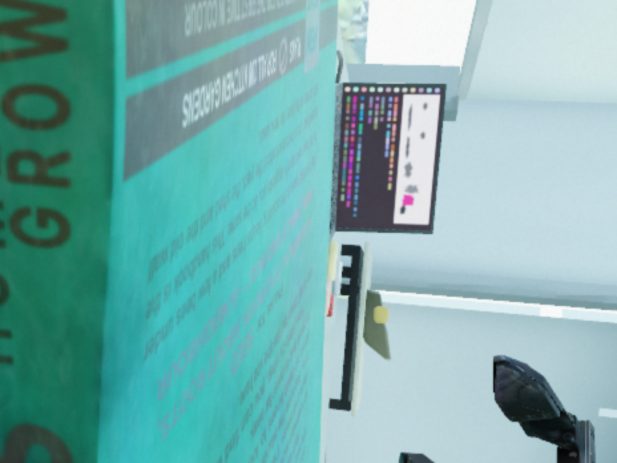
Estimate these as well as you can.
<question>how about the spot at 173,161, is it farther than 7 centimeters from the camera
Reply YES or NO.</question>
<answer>YES</answer>
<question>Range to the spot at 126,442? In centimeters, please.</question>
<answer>11.3 centimeters</answer>
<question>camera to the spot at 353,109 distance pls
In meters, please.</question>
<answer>1.609 meters</answer>
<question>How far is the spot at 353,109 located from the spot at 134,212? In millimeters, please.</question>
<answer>1529 millimeters</answer>
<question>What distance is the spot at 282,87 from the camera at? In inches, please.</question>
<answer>7.0 inches</answer>
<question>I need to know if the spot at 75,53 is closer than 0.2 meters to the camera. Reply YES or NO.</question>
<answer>YES</answer>
